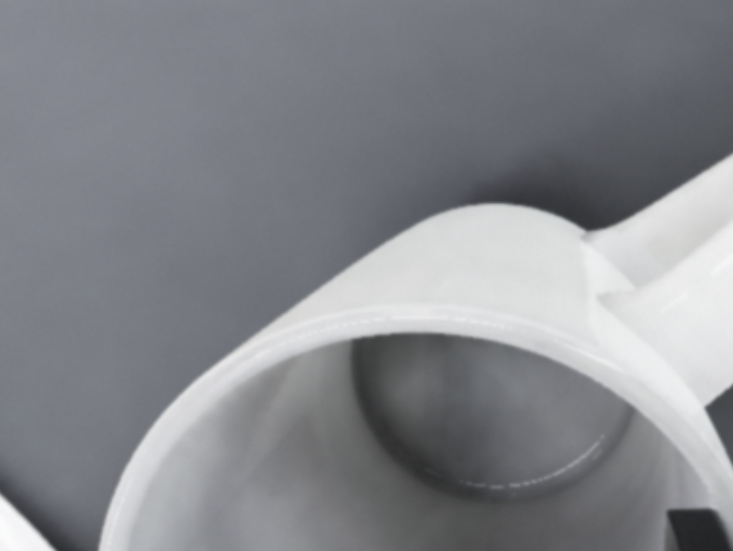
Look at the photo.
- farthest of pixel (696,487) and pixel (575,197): pixel (575,197)
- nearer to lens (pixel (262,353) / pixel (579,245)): pixel (262,353)
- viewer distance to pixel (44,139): 30 centimeters
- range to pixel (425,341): 27 centimeters
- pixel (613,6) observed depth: 27 centimeters
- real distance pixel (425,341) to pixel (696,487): 9 centimeters
